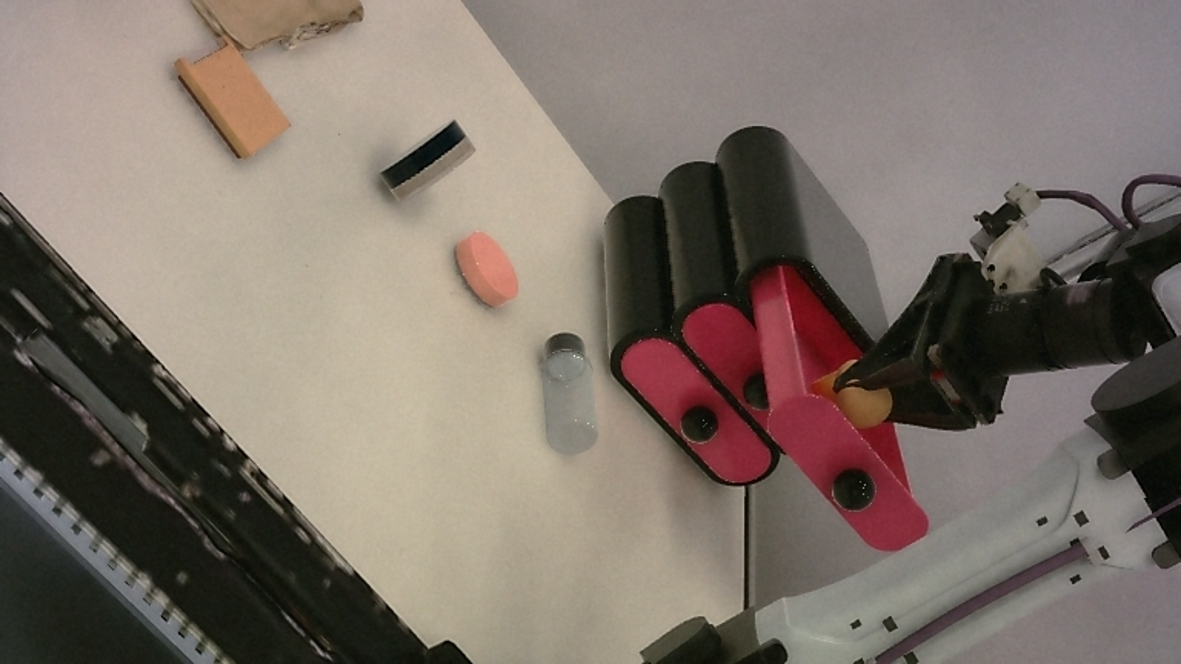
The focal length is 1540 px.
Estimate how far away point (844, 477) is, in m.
1.083
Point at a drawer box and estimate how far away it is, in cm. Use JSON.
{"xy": [720, 318], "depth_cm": 119.6}
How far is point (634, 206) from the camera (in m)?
1.341
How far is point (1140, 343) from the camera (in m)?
1.005
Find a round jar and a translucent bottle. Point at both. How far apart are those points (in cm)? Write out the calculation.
Round jar: pixel (400, 194), depth: about 104.0 cm
Translucent bottle: pixel (578, 426), depth: about 106.4 cm
Difference across the image: about 19.9 cm
Depth difference = 106.4 - 104.0 = 2.4 cm
Total distance = sqrt(difference across the image^2 + depth difference^2) = sqrt(19.9^2 + 2.4^2) = 20.0 cm
